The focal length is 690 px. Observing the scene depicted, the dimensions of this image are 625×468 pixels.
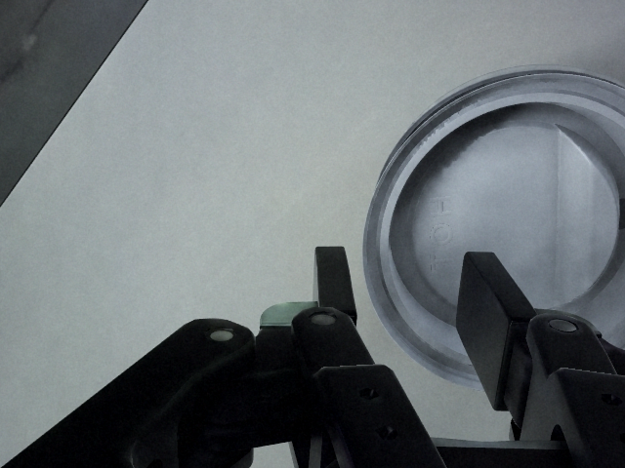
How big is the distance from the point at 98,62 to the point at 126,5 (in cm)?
11.7

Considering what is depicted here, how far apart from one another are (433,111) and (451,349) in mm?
68

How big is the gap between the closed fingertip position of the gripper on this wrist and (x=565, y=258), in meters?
0.059

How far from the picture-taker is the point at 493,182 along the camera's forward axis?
19.7cm

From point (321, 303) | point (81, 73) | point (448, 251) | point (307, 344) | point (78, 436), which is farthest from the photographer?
point (81, 73)

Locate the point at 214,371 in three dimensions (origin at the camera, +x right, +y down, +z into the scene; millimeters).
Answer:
(-16, 22, 111)

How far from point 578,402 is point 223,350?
0.055 metres

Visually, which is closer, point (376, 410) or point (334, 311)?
point (376, 410)

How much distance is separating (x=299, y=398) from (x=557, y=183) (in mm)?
110

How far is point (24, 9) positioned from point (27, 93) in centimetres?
15.0

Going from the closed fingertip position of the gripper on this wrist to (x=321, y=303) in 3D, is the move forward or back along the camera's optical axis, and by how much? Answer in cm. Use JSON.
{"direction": "back", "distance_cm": 3.3}

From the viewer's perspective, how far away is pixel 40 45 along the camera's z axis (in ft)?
4.091

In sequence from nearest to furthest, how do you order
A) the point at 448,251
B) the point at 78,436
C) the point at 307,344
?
1. the point at 78,436
2. the point at 307,344
3. the point at 448,251

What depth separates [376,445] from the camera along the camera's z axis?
87 millimetres

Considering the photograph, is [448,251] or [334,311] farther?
[448,251]

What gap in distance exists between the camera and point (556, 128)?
19.3 centimetres

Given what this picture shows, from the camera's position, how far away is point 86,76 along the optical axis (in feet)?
4.098

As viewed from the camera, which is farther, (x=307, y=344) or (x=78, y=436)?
(x=307, y=344)

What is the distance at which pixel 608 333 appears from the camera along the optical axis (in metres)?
0.200

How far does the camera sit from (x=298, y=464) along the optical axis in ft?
0.401

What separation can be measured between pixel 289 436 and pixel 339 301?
0.029 m

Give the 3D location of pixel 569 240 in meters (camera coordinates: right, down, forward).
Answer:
(0.074, 0.002, 0.200)

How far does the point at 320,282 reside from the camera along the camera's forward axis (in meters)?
0.150

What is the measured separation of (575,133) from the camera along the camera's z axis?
0.636ft

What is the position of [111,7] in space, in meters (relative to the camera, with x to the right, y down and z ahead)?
(-0.349, -0.394, 1.197)

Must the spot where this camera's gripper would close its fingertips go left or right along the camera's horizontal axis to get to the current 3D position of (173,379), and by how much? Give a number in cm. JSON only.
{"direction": "left", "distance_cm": 4.4}

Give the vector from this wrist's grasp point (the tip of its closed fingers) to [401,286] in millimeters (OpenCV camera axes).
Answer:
(4, 3, 31)
